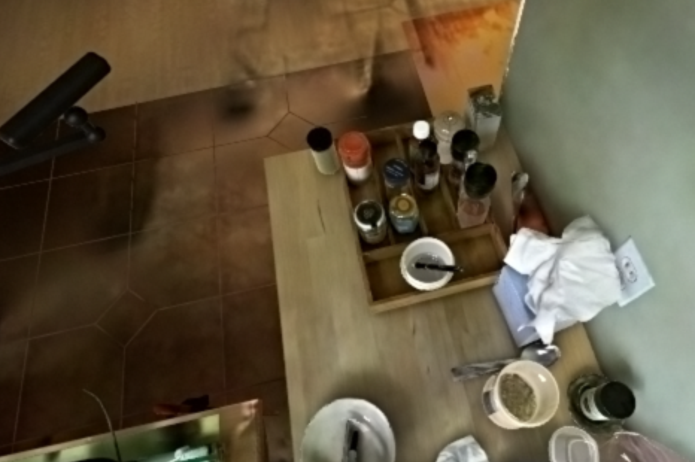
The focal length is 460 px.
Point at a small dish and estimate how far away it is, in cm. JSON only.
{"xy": [574, 385], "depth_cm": 74.2}
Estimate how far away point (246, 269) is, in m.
1.82
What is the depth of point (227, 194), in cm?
197.1
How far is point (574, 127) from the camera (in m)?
0.69
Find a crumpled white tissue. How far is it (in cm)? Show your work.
Location: (582, 260)
Opposite edges: (528, 287), (617, 268)
Span in the image = sqrt((617 - 528)^2 + (287 - 268)^2) = 91 px
Real span ≈ 12.9 cm
Distance from the camera = focal length * real span / span in the image = 460 * 12.9 / 91 = 65.2 cm
